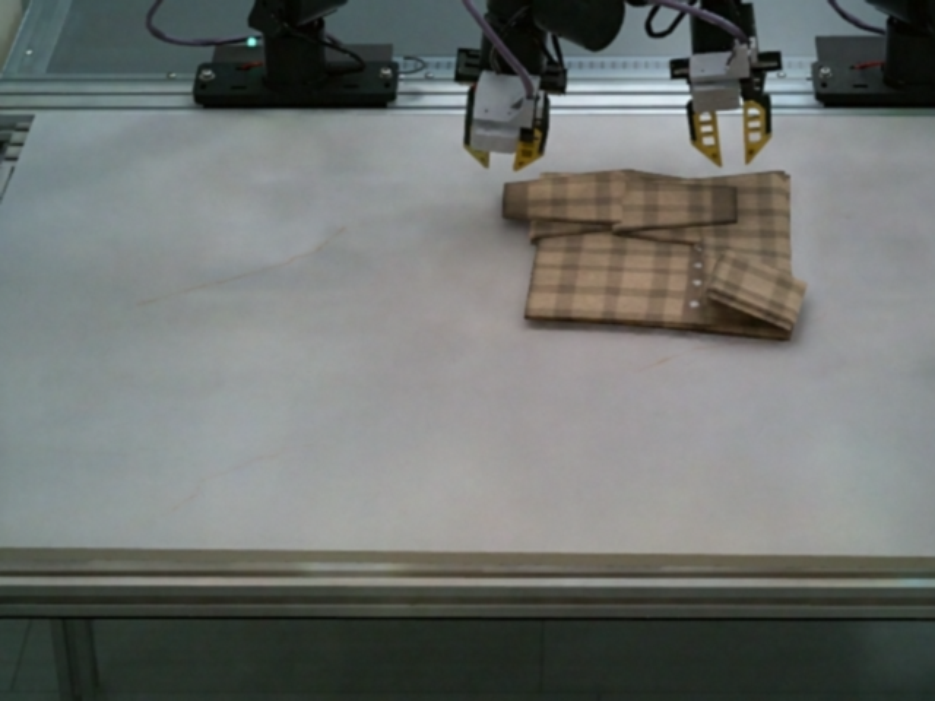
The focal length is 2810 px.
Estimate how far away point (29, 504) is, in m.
2.180
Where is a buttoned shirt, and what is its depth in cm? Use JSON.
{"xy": [655, 251], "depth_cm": 248.7}
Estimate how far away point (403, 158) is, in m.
2.653
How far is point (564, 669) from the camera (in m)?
3.210
